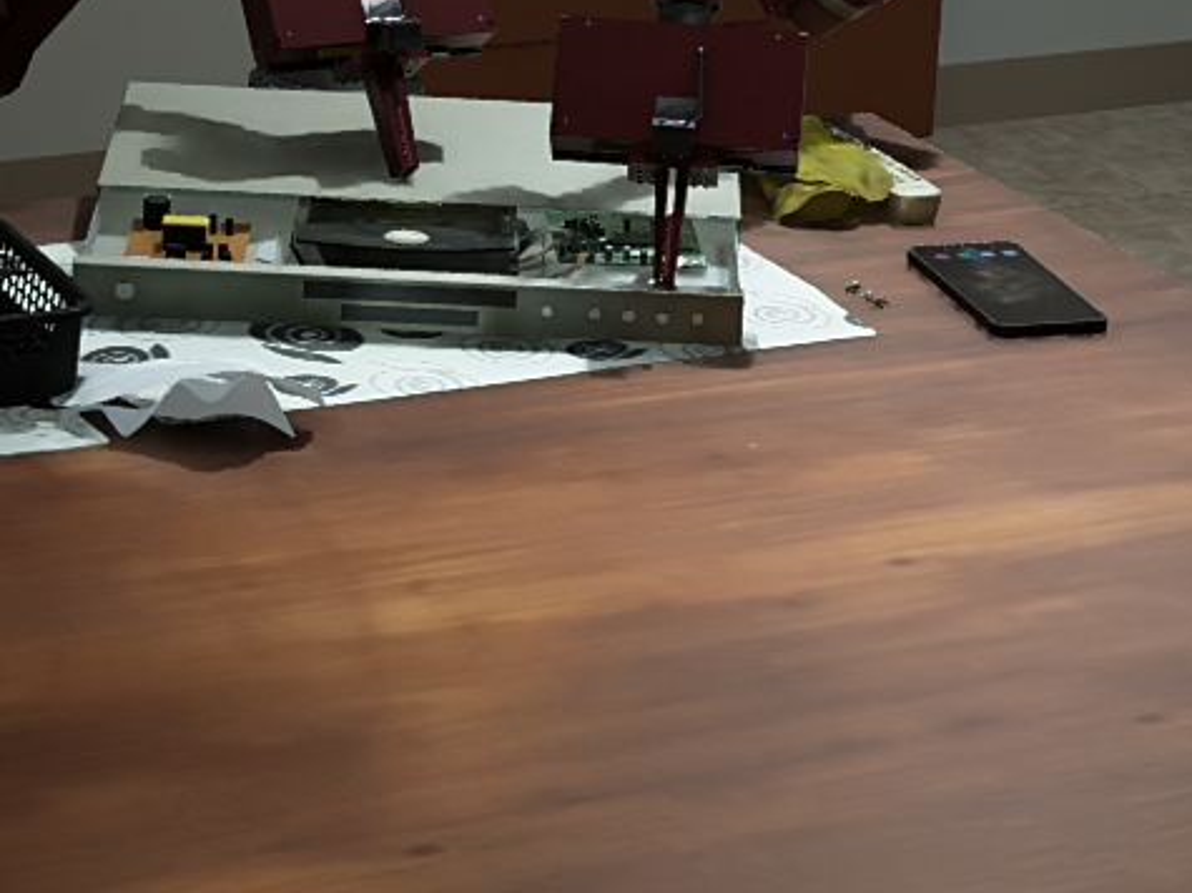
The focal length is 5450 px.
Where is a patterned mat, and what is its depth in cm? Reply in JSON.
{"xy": [53, 435], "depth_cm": 328.6}
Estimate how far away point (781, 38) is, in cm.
352.6
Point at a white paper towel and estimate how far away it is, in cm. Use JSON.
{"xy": [249, 382], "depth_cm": 328.3}
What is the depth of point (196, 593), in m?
3.069
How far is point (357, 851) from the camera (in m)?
2.755
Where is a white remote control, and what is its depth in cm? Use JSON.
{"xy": [917, 191], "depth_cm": 380.8}
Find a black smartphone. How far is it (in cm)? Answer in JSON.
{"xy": [1002, 292], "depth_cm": 365.3}
